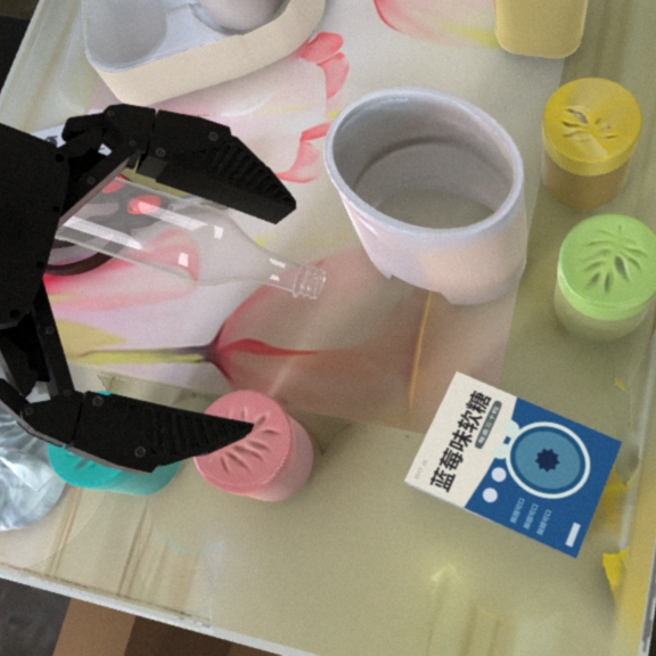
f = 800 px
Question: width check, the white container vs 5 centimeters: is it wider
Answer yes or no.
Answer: Yes.

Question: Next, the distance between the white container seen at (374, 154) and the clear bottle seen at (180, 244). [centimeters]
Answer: Around 15.0 centimeters.

